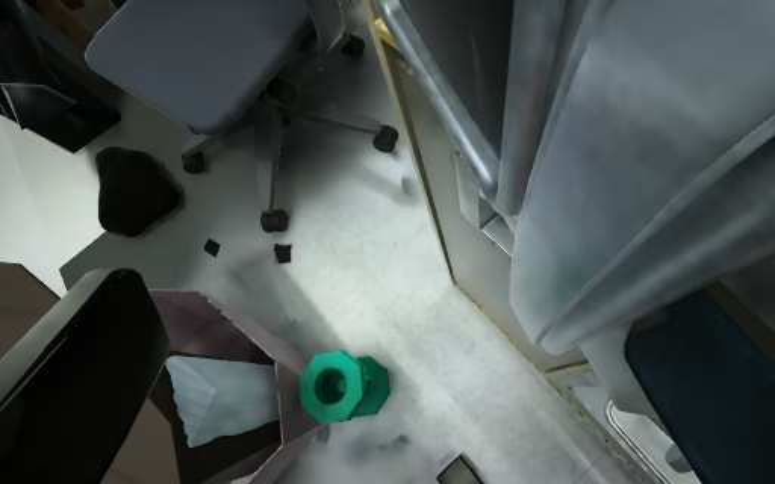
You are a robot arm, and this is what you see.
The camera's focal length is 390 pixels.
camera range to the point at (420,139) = 370 millimeters
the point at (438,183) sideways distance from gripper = 54 millimeters to the right
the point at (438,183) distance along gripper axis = 325 millimeters
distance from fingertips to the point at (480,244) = 401 millimeters
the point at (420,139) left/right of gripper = Right
